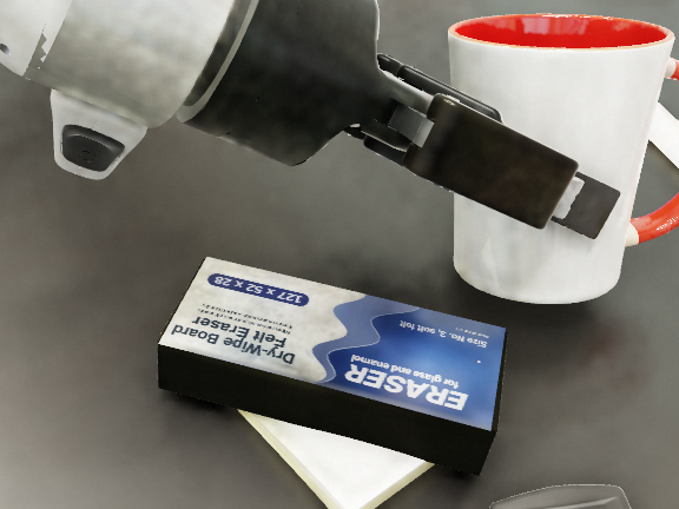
How far back from the lens is the point at 191,104 (m)? Leave out the unit.
=> 0.305
In this picture, how far from the camera is the eraser box at 439,383 (m)? Leave out the unit.
=> 0.314
What distance is the point at 195,281 from the camera at (m)? Leave out the unit.
=> 0.343
Distance between the point at 195,281 and the eraser box at 439,383 please
Give it in m. Leave out the unit.
=> 0.105
I'm trying to figure out how much farther back the point at 492,264 is than the point at 572,199. Any idea (m)? Leave out the unit.
=> 0.049
How far away from the viewer does the point at 535,72 sit (m)? Leave out the unit.
=> 0.325
